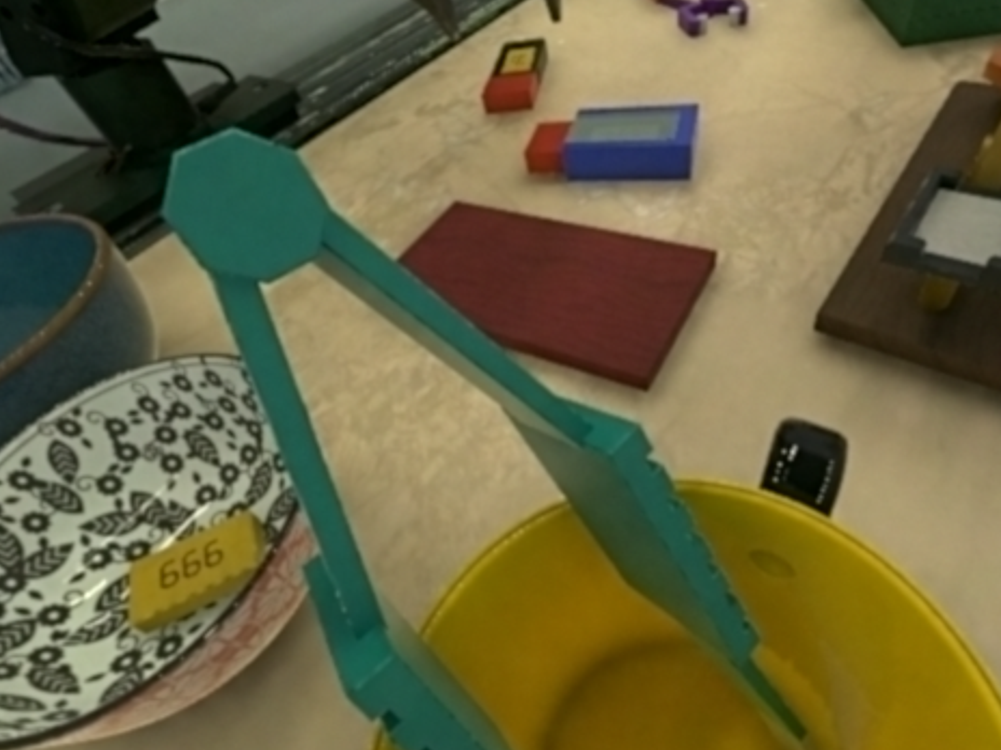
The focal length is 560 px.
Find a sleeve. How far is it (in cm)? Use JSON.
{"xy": [674, 149], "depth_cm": 30.7}
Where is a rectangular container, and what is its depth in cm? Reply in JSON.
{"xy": [499, 89], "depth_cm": 40.0}
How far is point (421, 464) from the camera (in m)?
0.226
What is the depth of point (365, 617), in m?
0.062
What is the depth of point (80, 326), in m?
0.214
